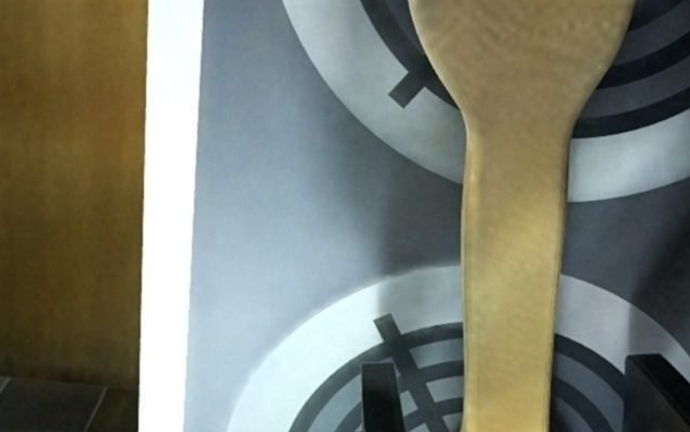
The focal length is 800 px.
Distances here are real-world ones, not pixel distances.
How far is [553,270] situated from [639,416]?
3.4cm

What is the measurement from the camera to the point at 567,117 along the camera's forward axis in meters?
0.145

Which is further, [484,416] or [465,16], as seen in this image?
[484,416]

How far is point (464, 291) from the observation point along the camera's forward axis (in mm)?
160

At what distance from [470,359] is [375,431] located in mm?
37

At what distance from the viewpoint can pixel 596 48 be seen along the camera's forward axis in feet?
0.462

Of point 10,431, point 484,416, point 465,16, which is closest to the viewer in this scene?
point 465,16

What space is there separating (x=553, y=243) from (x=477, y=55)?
4.0cm

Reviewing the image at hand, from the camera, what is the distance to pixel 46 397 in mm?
924

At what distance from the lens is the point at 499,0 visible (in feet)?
0.456

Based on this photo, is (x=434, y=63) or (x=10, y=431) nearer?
(x=434, y=63)

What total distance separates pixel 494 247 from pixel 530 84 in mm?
32

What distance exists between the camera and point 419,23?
5.54 inches

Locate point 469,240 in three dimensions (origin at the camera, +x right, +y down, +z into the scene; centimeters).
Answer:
(2.4, 0.5, 15.5)

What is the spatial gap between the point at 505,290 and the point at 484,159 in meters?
0.027

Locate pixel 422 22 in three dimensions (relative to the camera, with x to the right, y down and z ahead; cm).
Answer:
(1.4, -3.4, 14.0)

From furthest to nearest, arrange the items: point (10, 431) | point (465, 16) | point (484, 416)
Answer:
point (10, 431) > point (484, 416) > point (465, 16)

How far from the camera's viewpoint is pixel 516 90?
14.4 centimetres

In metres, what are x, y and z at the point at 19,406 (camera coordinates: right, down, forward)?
(-0.367, 0.214, 0.905)

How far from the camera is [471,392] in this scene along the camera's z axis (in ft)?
0.548

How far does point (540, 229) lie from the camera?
15.3cm

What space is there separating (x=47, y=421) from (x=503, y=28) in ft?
2.839

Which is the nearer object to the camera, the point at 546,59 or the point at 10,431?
the point at 546,59
